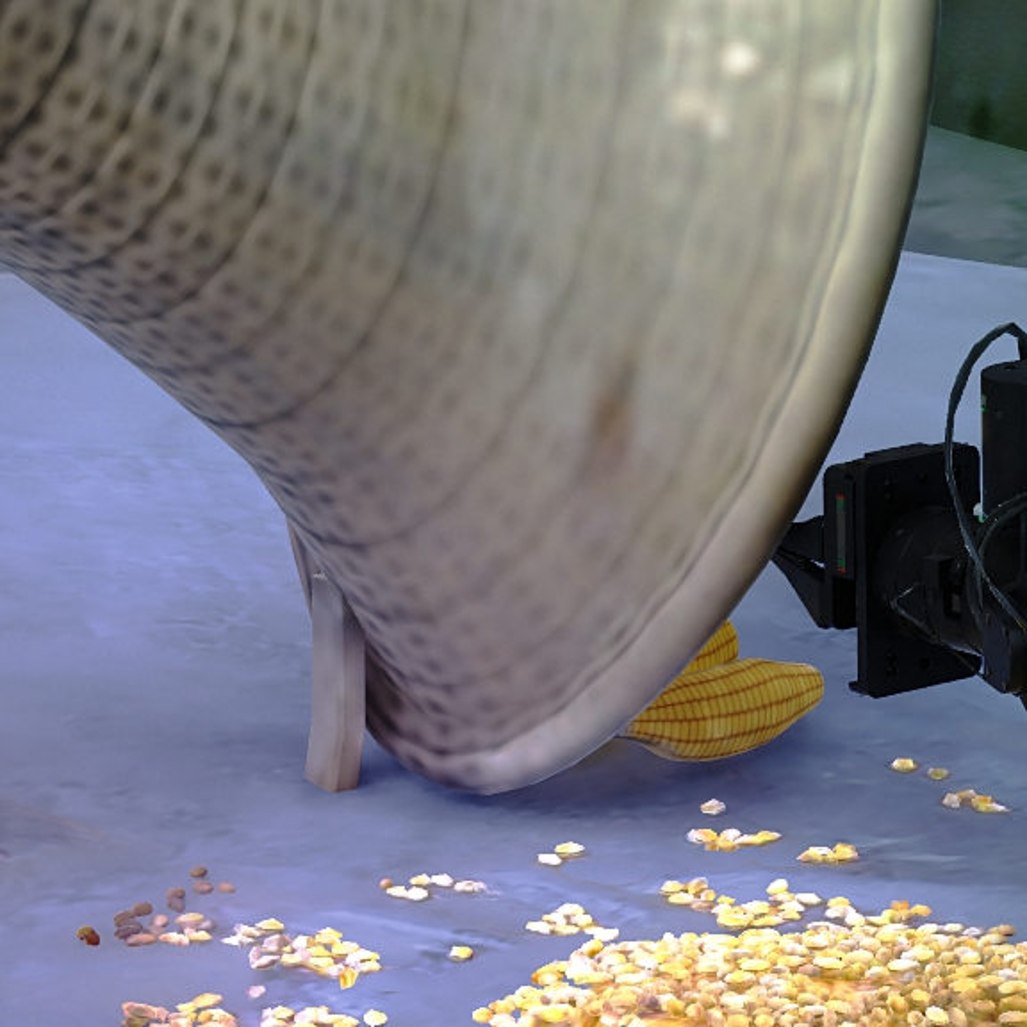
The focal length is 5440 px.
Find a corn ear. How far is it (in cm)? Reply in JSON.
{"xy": [683, 726], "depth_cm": 249.7}
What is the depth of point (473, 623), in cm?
240.1
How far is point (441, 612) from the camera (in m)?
2.41
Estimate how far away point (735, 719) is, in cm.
251.8
